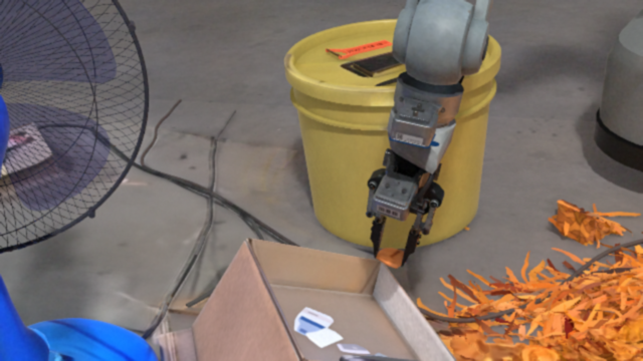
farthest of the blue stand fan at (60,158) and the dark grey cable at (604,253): dark grey cable
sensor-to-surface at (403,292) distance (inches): 36.2
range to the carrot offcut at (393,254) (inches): 35.0
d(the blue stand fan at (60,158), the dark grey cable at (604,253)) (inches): 31.9
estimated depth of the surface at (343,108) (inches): 39.0
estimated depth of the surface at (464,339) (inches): 36.0
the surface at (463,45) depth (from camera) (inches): 26.6
